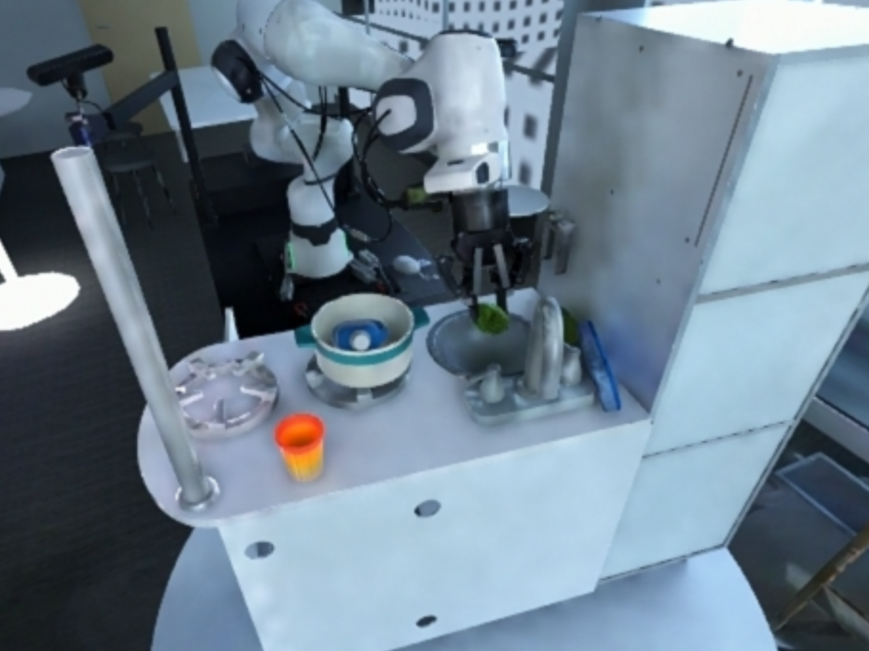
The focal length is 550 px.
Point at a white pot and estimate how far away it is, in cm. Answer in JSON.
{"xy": [340, 363], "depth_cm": 62.9}
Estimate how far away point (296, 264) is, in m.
1.430
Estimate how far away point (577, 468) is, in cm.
65.5
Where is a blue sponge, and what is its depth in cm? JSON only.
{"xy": [602, 373], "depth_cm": 60.9}
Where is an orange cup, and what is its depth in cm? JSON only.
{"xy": [306, 449], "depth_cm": 54.3}
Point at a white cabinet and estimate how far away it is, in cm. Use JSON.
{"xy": [784, 138], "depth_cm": 46.7}
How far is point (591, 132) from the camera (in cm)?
64.9
